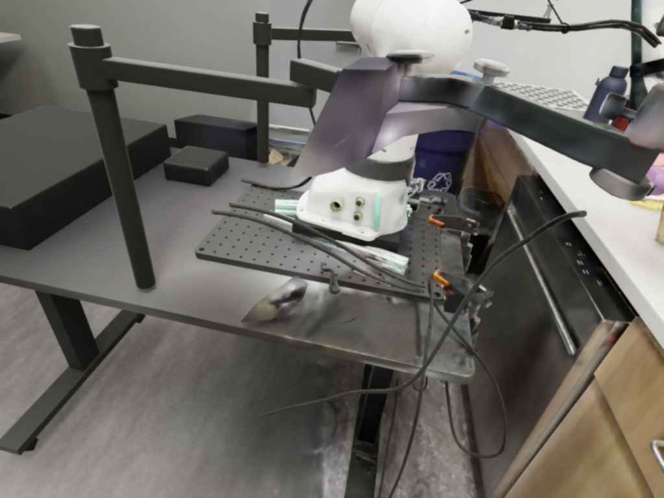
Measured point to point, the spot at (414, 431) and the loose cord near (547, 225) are 404 mm apart.
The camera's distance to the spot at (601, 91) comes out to 1134 mm.
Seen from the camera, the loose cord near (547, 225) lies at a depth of 294 mm.
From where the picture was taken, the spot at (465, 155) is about 2098 mm away.
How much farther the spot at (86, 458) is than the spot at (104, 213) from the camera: 340 mm.
